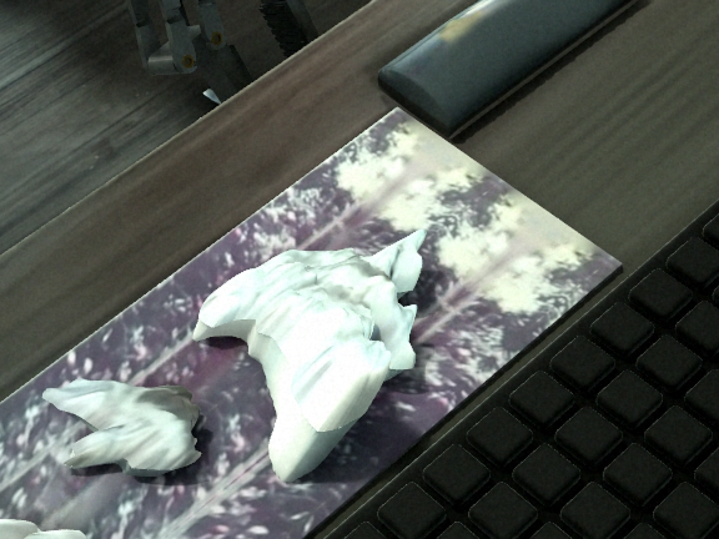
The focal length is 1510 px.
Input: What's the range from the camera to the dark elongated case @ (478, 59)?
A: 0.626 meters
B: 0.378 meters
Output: A
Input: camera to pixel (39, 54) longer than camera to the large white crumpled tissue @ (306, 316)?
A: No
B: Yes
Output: B
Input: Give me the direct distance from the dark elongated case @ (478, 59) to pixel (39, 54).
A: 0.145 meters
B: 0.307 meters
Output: B
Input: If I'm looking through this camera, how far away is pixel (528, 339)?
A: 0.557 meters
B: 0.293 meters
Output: A
